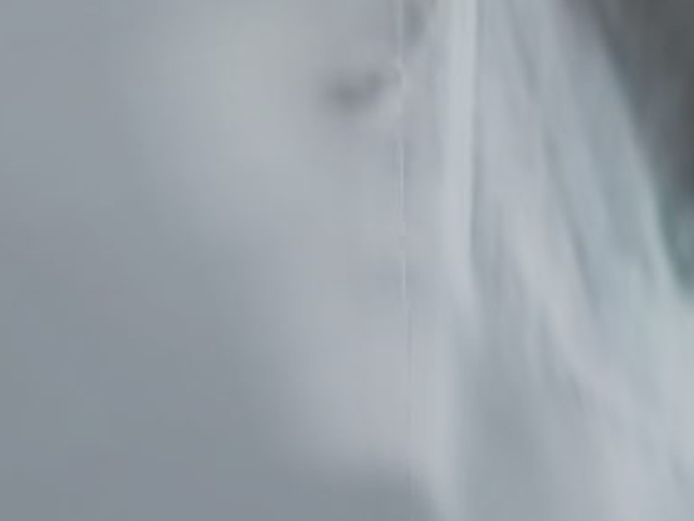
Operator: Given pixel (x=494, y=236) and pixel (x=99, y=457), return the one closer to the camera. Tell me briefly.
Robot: Pixel (x=494, y=236) is nearer the lens.
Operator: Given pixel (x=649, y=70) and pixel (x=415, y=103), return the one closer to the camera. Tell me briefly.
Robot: Pixel (x=649, y=70) is nearer the lens.
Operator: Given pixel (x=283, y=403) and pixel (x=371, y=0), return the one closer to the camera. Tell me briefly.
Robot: Pixel (x=371, y=0) is nearer the lens.
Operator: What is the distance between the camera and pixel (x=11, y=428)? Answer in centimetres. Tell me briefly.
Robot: Close to 52.2 centimetres.
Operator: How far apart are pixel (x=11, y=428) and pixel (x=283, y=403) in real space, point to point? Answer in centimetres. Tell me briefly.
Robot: Somewhere around 12.0 centimetres.
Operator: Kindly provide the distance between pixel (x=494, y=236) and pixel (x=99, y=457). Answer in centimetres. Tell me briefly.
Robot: About 25.6 centimetres, straight-line.
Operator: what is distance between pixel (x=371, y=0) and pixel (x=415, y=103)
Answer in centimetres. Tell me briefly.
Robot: Around 4.1 centimetres.
